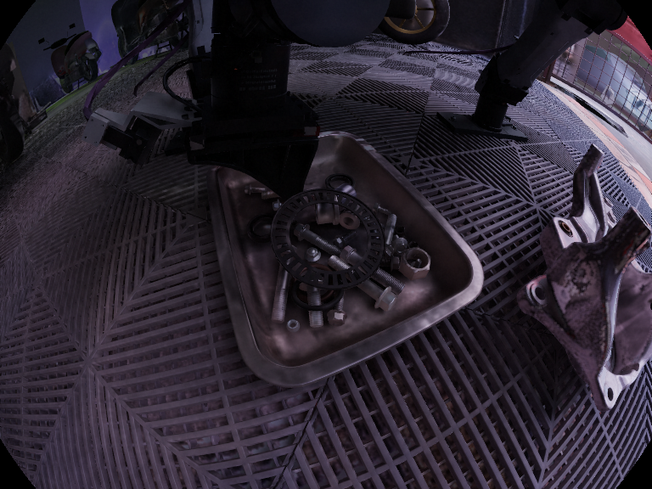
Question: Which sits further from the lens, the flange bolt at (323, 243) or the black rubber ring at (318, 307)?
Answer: the flange bolt

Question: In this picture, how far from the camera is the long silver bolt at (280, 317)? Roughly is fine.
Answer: 18cm

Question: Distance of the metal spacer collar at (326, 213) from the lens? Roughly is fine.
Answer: 23cm

